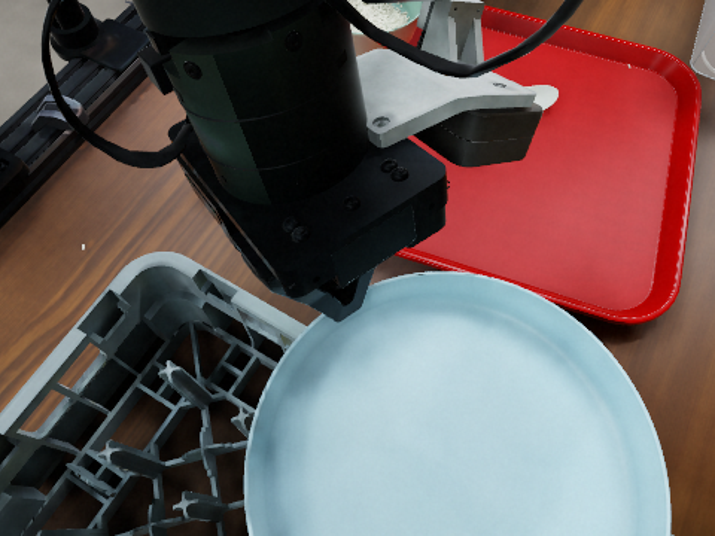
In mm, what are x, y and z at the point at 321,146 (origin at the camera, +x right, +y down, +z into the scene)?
(-11, -37, 172)

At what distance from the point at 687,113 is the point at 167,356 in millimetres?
507

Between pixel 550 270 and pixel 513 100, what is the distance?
0.277 metres

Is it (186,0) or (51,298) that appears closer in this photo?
(186,0)

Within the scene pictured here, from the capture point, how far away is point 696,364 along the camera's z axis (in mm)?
429

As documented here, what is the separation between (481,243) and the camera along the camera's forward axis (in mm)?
468

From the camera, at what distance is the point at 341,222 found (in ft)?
0.567

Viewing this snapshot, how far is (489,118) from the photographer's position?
20.5cm

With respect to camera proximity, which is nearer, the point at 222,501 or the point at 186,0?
the point at 186,0

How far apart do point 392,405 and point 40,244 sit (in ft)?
1.168

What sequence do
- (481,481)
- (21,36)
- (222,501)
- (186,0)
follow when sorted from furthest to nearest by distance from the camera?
1. (21,36)
2. (222,501)
3. (481,481)
4. (186,0)

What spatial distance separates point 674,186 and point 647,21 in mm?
219

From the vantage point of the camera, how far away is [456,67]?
13.7cm

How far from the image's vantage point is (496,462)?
0.865ft

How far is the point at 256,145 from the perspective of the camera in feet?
0.542

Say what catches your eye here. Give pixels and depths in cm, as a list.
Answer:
- gray dishwasher rack (163,289): 37.8 cm

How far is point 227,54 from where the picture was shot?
0.143m

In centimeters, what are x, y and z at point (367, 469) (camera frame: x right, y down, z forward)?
(0.5, 9.4, 26.0)
